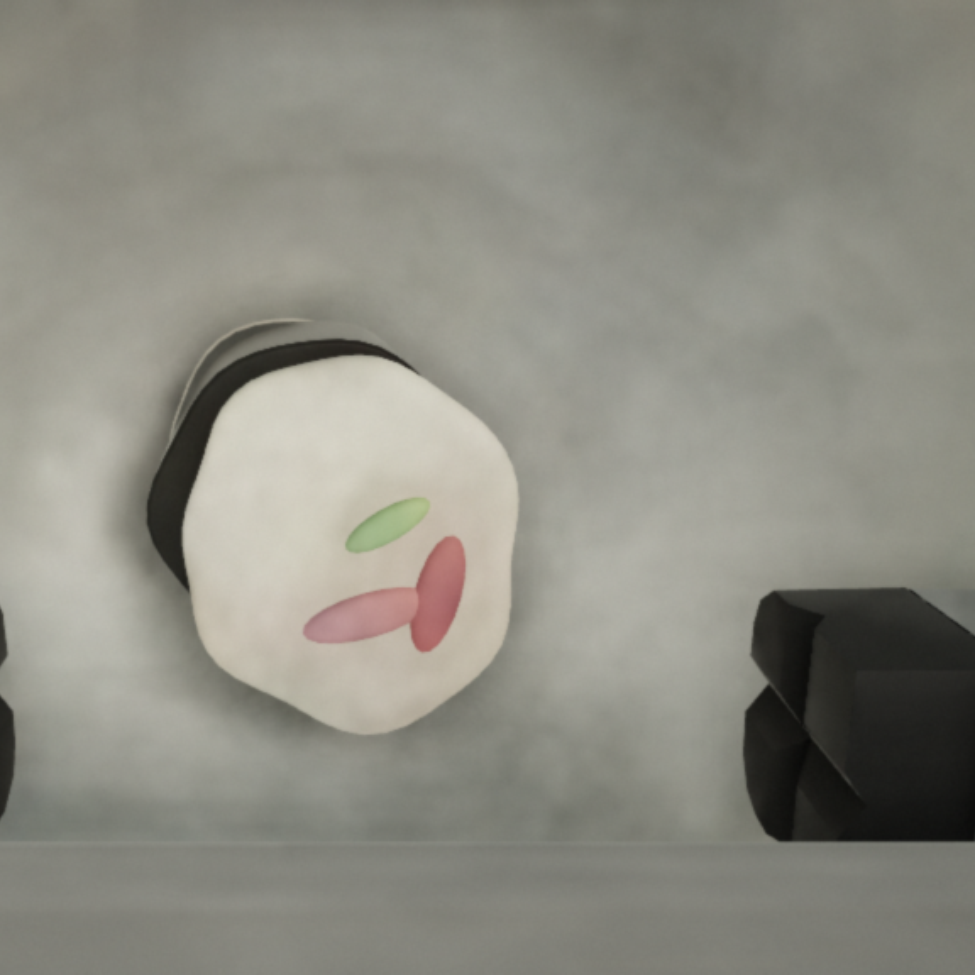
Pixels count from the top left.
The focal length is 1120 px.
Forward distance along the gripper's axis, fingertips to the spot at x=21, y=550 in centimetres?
3.7 centimetres

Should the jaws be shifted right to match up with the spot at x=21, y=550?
no

